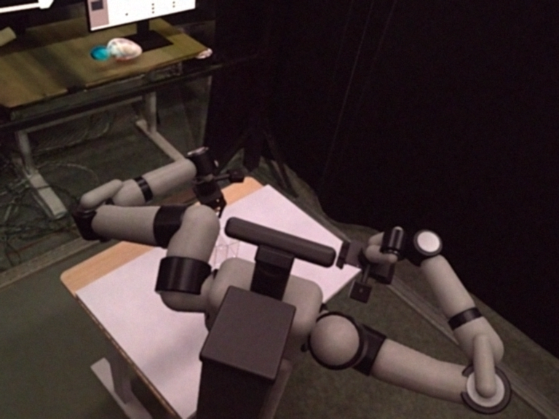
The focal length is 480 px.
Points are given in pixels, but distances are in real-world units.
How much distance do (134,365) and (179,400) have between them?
0.162m

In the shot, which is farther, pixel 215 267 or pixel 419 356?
pixel 215 267

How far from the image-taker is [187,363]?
126.6cm

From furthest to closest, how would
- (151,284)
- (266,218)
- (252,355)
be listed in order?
(266,218) → (151,284) → (252,355)

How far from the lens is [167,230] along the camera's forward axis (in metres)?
0.874

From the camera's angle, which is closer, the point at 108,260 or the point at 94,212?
the point at 94,212

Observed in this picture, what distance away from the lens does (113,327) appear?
1302 millimetres

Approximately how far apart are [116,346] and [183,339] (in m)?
0.178

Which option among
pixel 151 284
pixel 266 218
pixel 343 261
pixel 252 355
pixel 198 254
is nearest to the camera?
pixel 252 355

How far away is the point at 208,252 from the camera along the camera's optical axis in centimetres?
87.3

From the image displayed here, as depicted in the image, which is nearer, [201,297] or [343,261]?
[201,297]

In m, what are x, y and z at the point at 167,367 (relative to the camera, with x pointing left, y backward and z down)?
(0.293, -1.247, 0.415)

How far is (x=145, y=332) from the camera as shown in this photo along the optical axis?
1310mm

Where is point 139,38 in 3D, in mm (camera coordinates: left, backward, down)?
(669, -2272, -814)

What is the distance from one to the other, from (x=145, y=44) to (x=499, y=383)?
207.5cm

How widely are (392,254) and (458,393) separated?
287 millimetres

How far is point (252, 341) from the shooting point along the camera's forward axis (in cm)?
66.3

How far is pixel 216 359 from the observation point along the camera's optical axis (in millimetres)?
636

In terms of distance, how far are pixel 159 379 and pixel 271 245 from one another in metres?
0.687

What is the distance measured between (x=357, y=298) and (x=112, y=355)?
90.5 centimetres

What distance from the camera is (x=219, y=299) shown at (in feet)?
2.655

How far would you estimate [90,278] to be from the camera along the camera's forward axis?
1.429 meters

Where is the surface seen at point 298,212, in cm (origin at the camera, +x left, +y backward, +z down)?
(-6.9, -175.9, 1.2)
